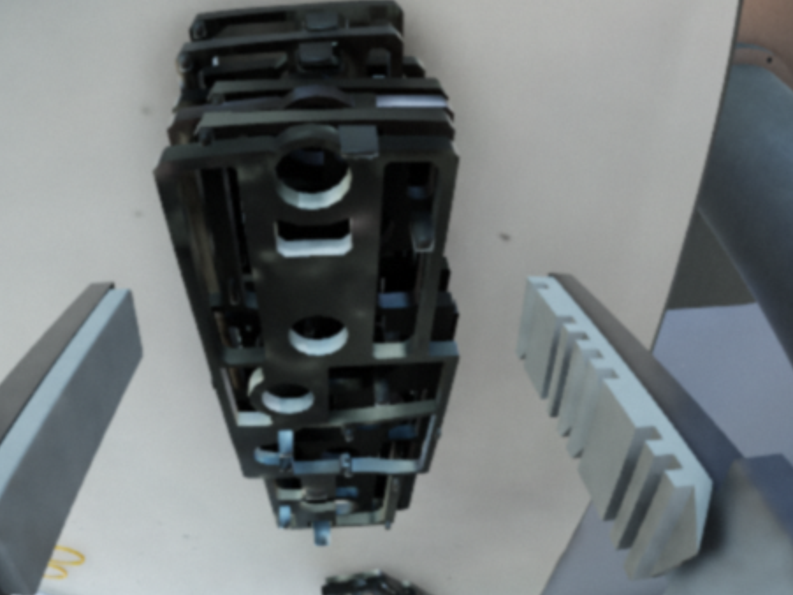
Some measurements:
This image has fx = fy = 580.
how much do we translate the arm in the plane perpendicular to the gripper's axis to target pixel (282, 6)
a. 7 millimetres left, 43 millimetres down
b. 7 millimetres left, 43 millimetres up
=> b
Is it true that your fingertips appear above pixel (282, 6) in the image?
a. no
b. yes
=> a
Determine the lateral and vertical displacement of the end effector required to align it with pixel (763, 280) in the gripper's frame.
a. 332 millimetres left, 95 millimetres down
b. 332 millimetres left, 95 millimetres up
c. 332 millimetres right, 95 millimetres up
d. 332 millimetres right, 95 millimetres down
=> d
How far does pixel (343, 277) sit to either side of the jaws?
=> 2 millimetres right
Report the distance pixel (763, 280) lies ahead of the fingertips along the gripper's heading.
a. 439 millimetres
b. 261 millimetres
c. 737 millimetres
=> b
